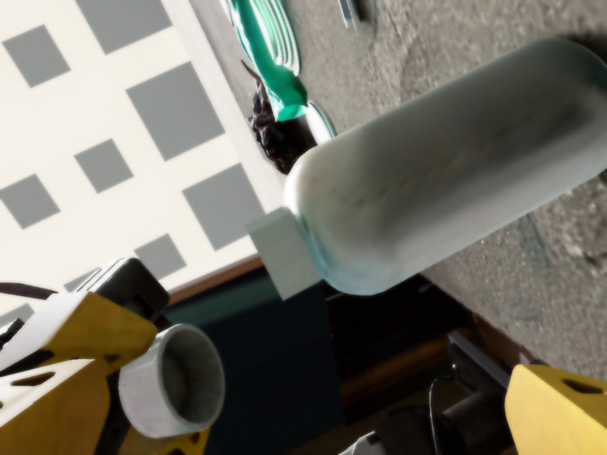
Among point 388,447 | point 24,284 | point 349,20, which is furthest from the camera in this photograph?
point 388,447

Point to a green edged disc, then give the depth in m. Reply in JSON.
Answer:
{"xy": [280, 58], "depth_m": 0.629}

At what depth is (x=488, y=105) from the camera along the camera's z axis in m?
0.181

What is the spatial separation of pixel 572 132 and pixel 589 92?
1.8 cm

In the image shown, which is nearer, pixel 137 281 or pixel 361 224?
pixel 361 224

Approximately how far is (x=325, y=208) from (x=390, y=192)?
0.026 m

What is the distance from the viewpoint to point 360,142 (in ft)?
0.601

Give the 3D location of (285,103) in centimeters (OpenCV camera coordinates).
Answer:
(-2.6, -18.0, 64.1)

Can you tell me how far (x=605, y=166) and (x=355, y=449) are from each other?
1.187ft

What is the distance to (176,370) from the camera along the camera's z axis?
0.704ft

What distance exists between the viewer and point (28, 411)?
7.1 centimetres

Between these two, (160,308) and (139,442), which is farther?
(160,308)

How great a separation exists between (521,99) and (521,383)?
0.132 meters

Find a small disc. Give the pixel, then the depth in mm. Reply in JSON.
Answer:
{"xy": [315, 116], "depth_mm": 641}

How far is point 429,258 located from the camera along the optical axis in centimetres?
18.8

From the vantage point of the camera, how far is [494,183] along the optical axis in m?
0.179

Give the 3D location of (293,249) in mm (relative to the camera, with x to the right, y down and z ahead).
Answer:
(-4, 9, 185)

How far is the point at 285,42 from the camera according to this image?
0.595 m

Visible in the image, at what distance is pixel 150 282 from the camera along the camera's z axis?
283 millimetres
